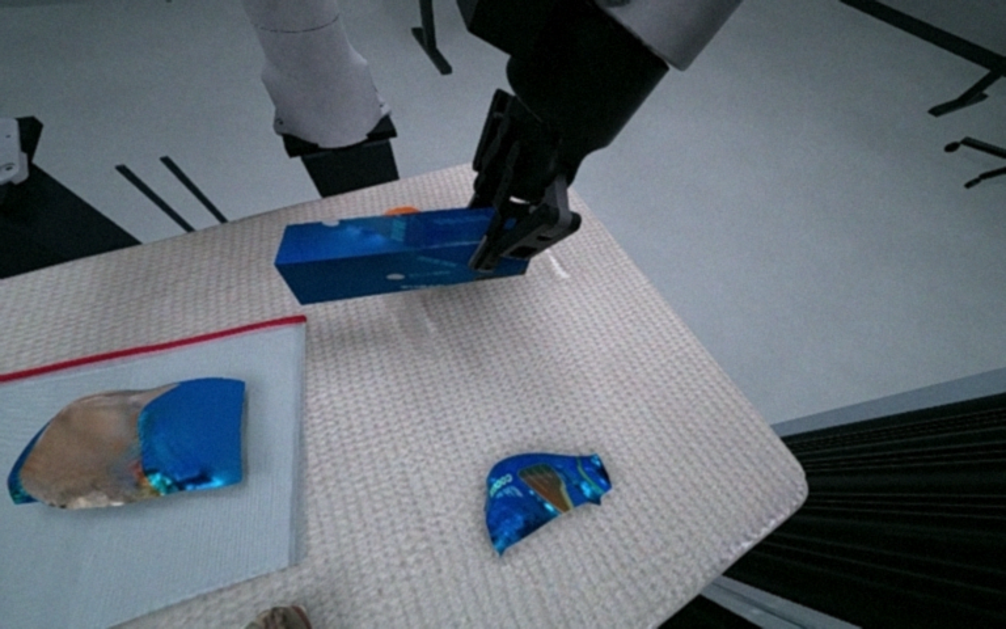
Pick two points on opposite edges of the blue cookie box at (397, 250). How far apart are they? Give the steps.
Real size ≈ 14.5 cm
Edge pixels: (276, 267), (479, 240)
Size in pixels = √((479 - 276)² + (267 - 240)²) = 205 px
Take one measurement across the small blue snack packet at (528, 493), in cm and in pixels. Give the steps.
Real size ≈ 11.6 cm
Edge pixels: (486, 516), (599, 457)
Size in pixels = √((599 - 486)² + (516 - 457)²) = 127 px
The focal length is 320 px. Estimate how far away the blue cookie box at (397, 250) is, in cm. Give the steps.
Depth = focal length · real size / size in pixels = 320 · 14.5 / 205 = 22.6 cm
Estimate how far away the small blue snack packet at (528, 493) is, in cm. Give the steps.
Depth = focal length · real size / size in pixels = 320 · 11.6 / 127 = 29.2 cm
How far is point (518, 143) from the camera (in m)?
0.19
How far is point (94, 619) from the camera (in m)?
0.23
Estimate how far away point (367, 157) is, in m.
0.54
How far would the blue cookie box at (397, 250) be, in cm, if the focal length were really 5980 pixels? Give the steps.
Depth = focal length · real size / size in pixels = 5980 · 14.5 / 205 = 423.0 cm
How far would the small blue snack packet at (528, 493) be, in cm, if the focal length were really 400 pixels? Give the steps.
Depth = focal length · real size / size in pixels = 400 · 11.6 / 127 = 36.5 cm
